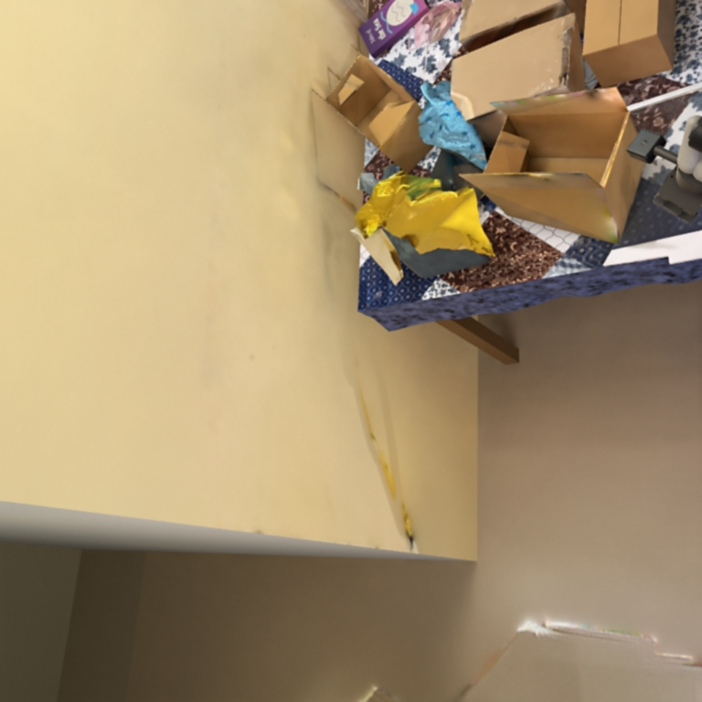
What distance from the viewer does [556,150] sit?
164.7 cm

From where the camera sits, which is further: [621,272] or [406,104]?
[406,104]

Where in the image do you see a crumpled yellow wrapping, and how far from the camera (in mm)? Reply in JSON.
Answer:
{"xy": [398, 196], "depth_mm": 1788}

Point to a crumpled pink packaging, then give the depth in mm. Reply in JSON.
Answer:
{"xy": [441, 15], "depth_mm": 1994}

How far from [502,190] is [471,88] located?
1.054 ft

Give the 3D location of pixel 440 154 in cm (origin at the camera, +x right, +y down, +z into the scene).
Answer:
(21.7, -47.7, 176.6)

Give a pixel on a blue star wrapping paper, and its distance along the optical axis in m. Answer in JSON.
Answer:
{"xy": [443, 129], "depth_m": 1.753}

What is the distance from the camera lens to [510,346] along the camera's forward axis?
94.45 inches

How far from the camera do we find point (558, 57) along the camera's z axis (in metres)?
1.601

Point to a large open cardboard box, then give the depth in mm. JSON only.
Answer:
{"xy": [573, 153], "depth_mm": 1628}

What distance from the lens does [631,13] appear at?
151.6cm

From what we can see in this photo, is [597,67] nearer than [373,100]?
Yes

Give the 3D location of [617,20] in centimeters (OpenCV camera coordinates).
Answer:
(56.3, -69.8, 153.1)

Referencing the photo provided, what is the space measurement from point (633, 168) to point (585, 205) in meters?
0.135

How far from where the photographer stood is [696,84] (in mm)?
1514

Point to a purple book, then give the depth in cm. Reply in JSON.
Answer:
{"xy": [384, 19], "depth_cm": 213.8}

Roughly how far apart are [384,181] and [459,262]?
30.6cm

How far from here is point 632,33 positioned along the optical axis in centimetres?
150.0

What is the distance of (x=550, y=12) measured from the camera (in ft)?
5.493

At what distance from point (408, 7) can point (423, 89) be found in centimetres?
43.5

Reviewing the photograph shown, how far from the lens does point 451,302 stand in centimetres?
179.8

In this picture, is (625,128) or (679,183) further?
(625,128)
